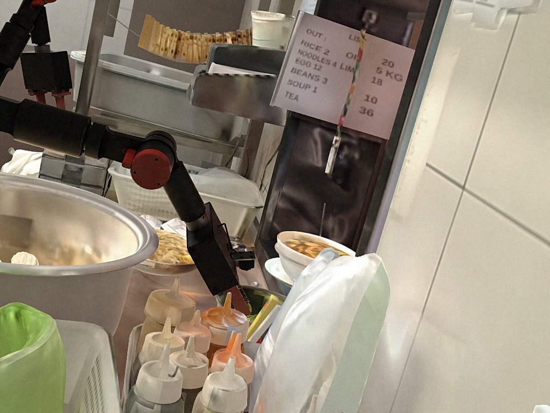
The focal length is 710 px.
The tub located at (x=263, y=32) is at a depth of 1.78 metres.
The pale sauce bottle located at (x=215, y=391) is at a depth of 0.78 metres.
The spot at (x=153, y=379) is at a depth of 0.76 metres.
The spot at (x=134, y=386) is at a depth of 0.79 metres.
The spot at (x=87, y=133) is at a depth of 0.97 metres.
